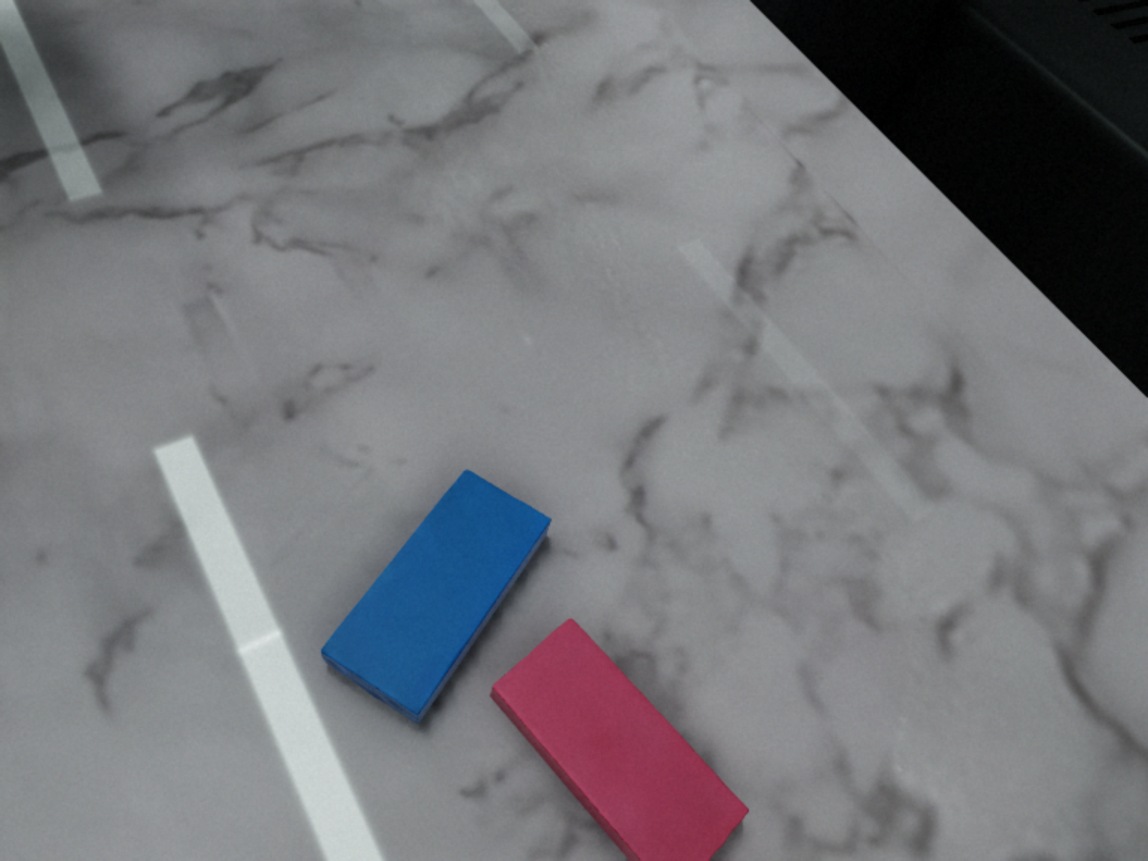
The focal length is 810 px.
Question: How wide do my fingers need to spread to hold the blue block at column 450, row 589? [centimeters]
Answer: 2.0 cm.

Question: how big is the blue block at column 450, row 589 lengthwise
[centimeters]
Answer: 4.3 cm.

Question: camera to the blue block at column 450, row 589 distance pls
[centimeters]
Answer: 14.3 cm.

